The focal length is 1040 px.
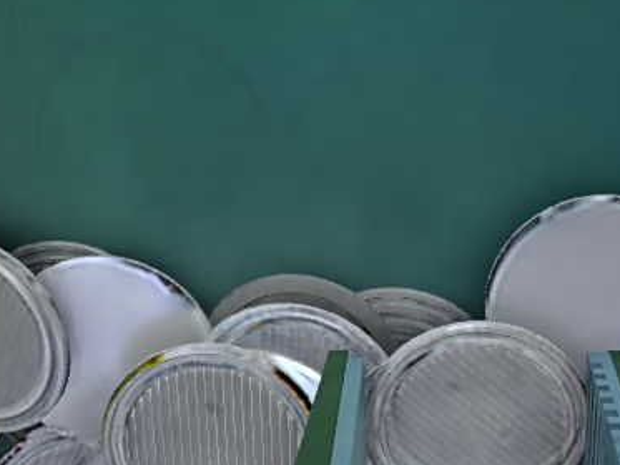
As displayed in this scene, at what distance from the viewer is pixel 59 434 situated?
0.723ft

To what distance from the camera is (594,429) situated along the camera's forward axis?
0.580ft

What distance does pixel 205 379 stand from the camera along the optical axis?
0.20 meters

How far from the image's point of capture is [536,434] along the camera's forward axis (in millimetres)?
189

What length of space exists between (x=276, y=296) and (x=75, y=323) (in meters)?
0.04

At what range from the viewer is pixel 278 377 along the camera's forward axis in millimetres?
194

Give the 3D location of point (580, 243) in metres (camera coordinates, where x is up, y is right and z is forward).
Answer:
(-0.002, 0.048, 0.181)

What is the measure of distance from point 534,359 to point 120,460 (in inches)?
3.17

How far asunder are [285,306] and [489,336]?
3.8 centimetres

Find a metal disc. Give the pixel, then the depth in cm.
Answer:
(446, 389), 18.8 cm

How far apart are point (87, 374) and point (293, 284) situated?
1.80 inches

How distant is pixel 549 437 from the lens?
189 mm

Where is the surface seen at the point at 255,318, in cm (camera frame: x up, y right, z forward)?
(-1.6, -1.0, 19.6)

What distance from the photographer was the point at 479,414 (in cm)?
18.9

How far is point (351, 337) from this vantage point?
19.3 centimetres
